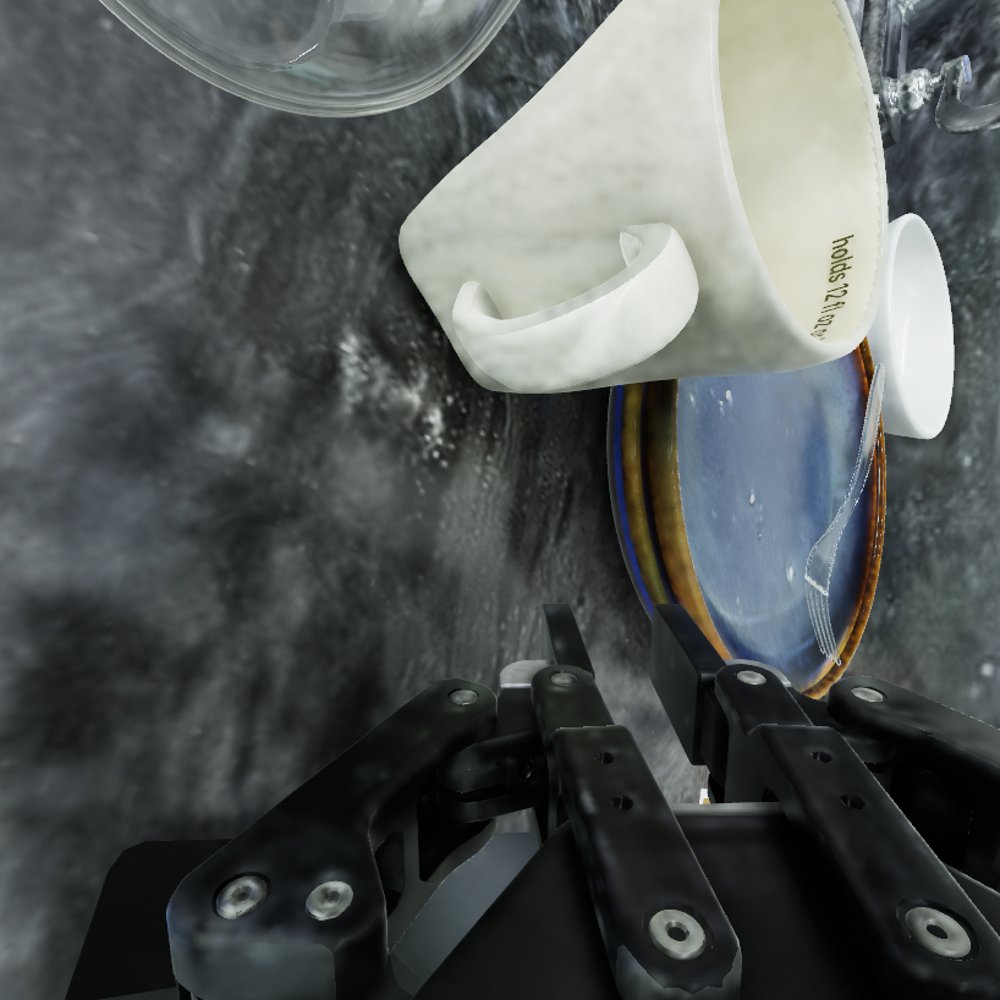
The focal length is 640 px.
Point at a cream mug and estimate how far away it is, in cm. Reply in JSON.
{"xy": [707, 116], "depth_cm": 11.0}
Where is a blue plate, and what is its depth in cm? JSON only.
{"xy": [621, 477], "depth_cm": 23.4}
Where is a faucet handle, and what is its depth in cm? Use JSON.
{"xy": [987, 116], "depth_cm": 39.2}
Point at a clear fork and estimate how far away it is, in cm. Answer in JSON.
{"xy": [818, 561], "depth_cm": 32.6}
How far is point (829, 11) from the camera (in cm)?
15.3
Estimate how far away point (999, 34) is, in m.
0.50
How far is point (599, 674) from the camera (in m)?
0.26
